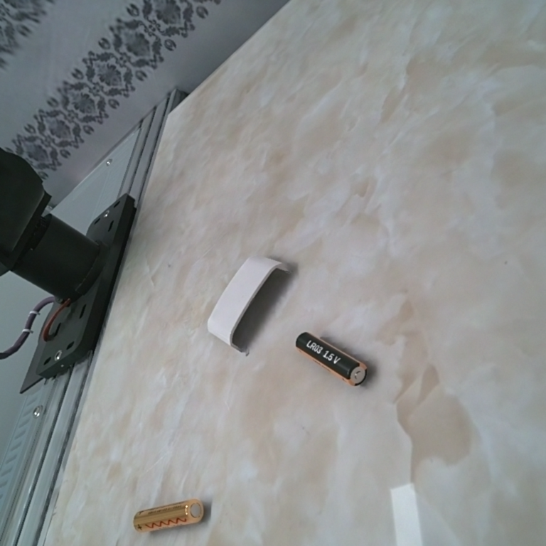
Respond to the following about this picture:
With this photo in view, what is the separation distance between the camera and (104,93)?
0.759m

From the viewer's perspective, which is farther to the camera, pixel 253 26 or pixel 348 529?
pixel 253 26

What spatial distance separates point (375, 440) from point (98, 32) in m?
0.649

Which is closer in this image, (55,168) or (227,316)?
(227,316)

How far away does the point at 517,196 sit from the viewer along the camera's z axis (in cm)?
23.5

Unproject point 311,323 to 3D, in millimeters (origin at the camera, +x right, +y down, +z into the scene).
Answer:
(19, 25, 287)

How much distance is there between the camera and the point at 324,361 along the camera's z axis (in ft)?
0.820

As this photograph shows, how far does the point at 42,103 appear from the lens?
77.3 cm

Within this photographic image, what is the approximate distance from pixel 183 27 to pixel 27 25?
19.0 centimetres

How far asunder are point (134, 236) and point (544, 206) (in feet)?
1.330

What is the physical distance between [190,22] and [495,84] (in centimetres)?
49.9

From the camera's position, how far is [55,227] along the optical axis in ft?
1.655

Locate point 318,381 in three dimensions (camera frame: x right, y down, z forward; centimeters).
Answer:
(2.1, 4.9, 26.1)

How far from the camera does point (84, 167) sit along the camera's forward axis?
84.7 centimetres

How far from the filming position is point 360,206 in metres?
0.310

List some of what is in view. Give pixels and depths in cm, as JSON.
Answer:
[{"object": "gold battery", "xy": [191, 509], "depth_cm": 26.3}]

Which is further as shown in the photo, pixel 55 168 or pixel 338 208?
pixel 55 168

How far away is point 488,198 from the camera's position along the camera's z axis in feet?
0.809
